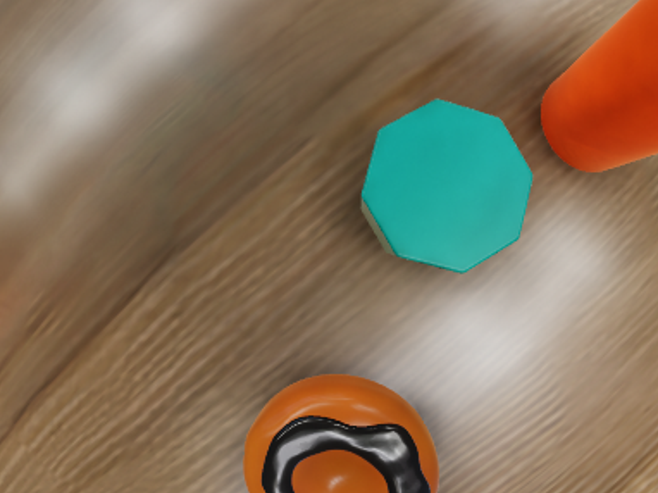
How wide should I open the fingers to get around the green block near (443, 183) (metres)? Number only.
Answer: 0.037
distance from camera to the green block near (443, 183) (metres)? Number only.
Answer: 0.096
